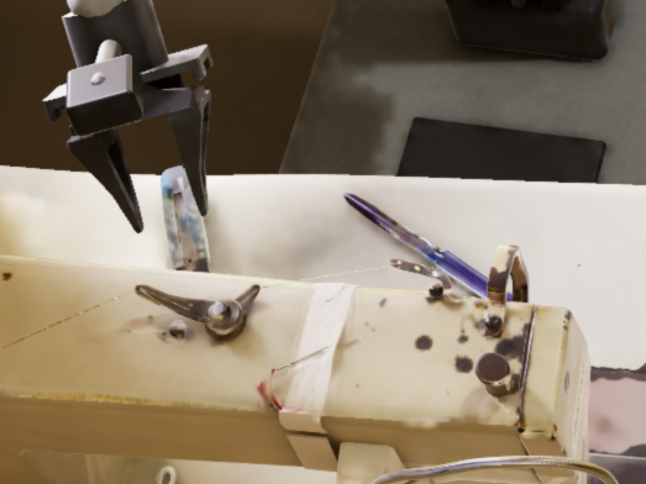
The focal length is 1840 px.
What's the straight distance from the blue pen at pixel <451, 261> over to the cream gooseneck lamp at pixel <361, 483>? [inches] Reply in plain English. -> They're about 10.6 inches apart.
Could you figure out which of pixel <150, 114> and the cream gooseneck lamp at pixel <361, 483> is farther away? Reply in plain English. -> Pixel <150, 114> is further away.
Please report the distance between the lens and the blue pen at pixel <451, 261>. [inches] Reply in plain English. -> Around 44.4 inches.
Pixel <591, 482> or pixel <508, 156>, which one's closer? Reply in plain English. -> Pixel <591, 482> sits closer.
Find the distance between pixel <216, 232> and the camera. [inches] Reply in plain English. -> Roughly 46.9 inches.
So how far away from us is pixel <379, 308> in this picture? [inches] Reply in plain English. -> The camera is 35.1 inches from pixel <379, 308>.
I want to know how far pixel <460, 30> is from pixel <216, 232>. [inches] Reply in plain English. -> Roughly 29.6 inches in a straight line.
